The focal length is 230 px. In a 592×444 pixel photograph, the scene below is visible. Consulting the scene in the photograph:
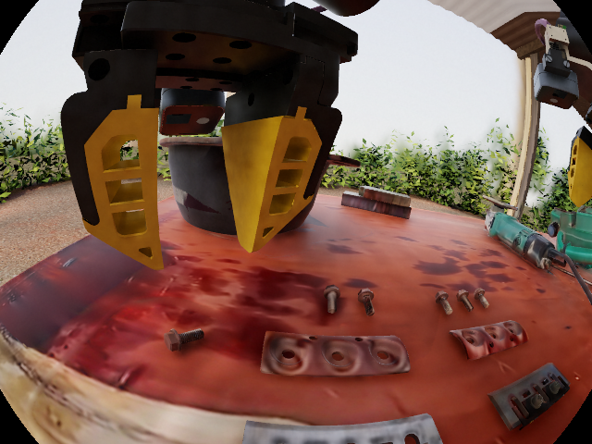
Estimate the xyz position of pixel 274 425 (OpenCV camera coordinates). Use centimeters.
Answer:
(-0.9, 8.0, 6.8)

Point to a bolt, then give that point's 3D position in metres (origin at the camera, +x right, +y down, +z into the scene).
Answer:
(175, 338), at (-0.059, 0.057, 0.094)

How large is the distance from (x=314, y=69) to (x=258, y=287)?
14.7 cm

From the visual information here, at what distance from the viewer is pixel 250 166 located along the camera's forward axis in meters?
0.089

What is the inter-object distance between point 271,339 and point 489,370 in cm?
13.8

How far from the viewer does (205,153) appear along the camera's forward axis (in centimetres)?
21.0

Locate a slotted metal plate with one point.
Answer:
(497, 395)

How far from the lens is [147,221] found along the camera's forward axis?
63 millimetres

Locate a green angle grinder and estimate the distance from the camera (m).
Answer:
(533,246), 0.254 m

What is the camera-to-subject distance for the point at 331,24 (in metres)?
0.062

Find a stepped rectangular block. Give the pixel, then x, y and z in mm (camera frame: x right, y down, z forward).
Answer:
[353,202], at (123, -42, 488)

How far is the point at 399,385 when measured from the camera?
0.090 m

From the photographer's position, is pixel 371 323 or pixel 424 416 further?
pixel 371 323

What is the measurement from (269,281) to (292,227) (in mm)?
122

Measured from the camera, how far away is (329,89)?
0.069 meters

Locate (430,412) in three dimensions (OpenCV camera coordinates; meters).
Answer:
(0.063, 0.089, 0.071)

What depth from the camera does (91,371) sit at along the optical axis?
6.4cm

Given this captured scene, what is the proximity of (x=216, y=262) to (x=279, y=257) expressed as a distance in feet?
0.197

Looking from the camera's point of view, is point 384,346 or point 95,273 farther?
point 95,273

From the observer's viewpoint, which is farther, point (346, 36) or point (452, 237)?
point (452, 237)

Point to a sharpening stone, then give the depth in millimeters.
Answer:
(372,195), 465 millimeters

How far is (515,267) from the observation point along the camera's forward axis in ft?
0.809
